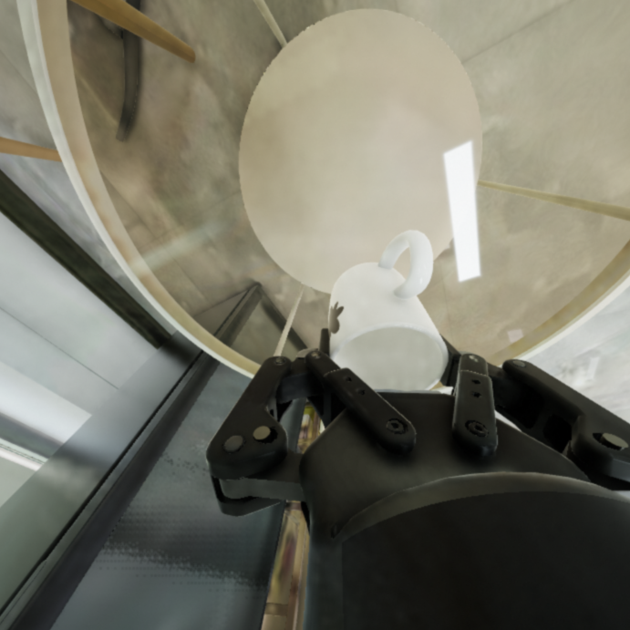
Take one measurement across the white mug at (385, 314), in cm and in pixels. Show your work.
Actual size ≈ 6.0 cm
Edge pixels: (328, 324), (424, 309)
Size in pixels = sqrt((424 - 328)^2 + (324 - 309)^2) = 97 px
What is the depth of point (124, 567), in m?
0.29
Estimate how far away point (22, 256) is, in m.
0.64
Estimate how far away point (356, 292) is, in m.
0.15
